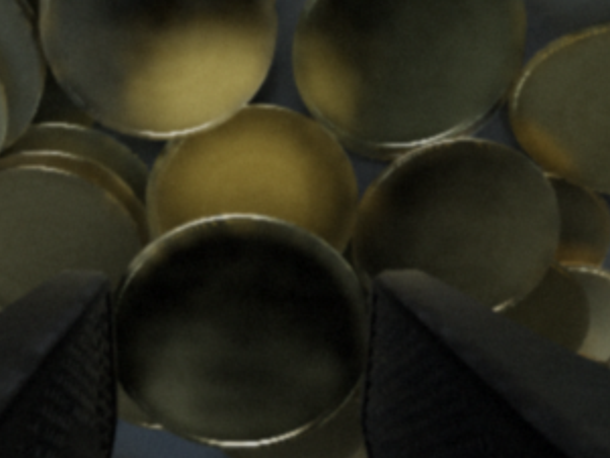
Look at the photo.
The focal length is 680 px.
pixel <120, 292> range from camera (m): 0.083
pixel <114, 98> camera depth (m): 0.100
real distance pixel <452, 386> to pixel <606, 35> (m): 0.060
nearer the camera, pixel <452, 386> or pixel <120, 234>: pixel <452, 386>
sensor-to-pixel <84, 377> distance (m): 0.068
